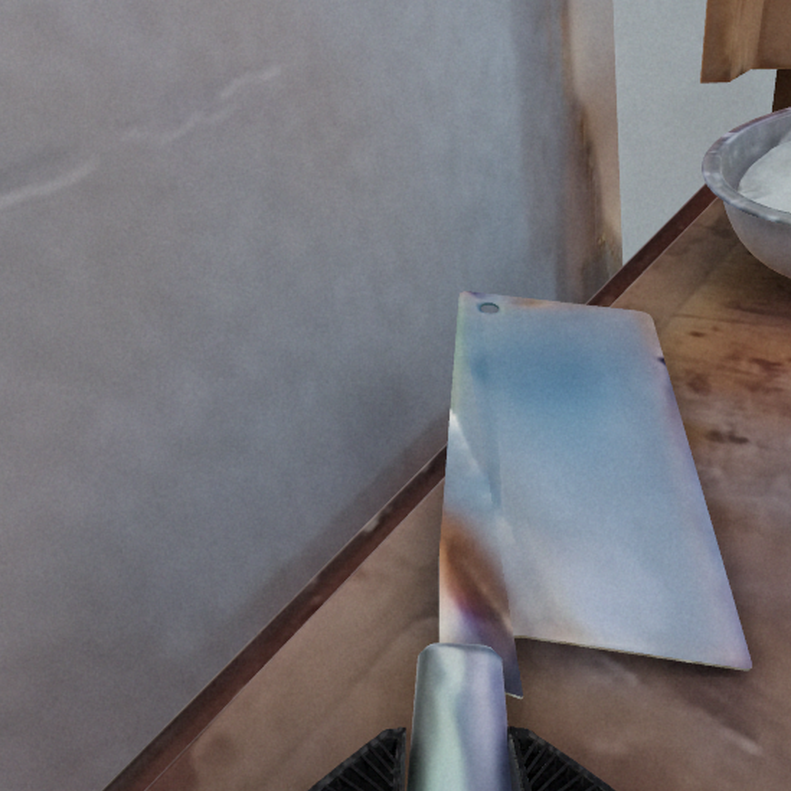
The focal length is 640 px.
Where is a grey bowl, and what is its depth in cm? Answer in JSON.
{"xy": [772, 242], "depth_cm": 28.2}
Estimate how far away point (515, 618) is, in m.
0.181
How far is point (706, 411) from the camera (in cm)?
25.8
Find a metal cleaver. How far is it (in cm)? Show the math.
Position in the image: (575, 565)
Edge pixels: (439, 555), (730, 588)
Apparent size = sqrt((730 - 439)^2 + (588 - 555)^2) = 293 px
Actual size ≈ 8.8 cm
Distance from the camera = focal length * actual size / apparent size = 640 * 8.8 / 293 = 19.2 cm
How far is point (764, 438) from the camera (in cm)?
24.1
